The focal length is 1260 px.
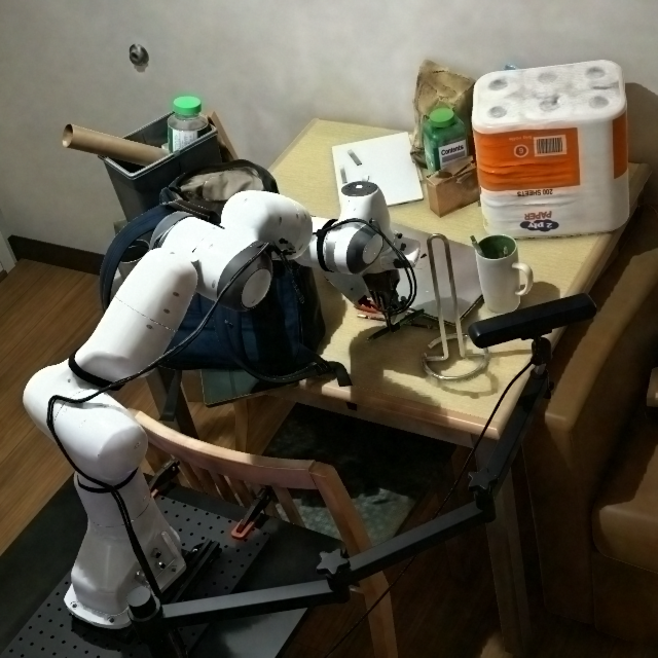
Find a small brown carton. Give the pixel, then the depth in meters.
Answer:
(450,193), 2.865 meters

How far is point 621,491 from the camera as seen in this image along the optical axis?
2.592 m

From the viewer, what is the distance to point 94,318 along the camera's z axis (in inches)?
161.95

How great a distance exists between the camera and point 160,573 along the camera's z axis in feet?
7.035

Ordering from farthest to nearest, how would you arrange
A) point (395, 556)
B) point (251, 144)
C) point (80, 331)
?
1. point (80, 331)
2. point (251, 144)
3. point (395, 556)

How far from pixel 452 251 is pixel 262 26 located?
34.02 inches

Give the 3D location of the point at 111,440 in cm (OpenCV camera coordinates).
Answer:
(-32.4, 16.6, 188.2)

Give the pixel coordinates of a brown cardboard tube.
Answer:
(112, 145)

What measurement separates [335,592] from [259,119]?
6.674ft

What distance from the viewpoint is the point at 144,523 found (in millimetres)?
2089

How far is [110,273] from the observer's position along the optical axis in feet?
8.198

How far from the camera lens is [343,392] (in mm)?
2517

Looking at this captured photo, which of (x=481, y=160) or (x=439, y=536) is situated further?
(x=481, y=160)

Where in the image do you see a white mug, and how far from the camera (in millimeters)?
(497, 268), 2513 millimeters

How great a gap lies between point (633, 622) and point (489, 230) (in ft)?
2.986

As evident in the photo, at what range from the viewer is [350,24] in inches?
120.40

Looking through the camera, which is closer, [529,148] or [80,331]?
[529,148]

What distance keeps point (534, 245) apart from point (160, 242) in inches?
40.25

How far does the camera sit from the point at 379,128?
3225 millimetres

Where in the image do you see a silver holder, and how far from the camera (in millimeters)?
(430, 238), 2325 millimeters

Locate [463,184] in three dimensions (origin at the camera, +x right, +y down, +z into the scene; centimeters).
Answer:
(30.4, -32.8, 286.6)
